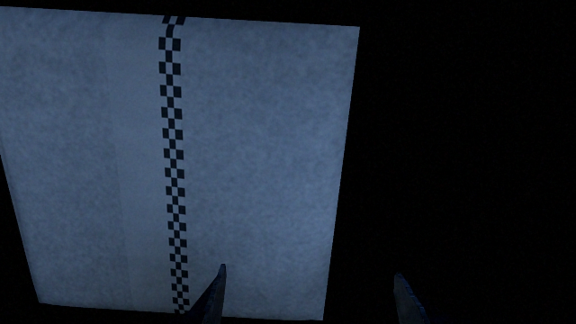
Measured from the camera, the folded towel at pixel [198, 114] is 161 millimetres away.
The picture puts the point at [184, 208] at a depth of 179 millimetres.
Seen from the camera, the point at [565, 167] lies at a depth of 174 millimetres.
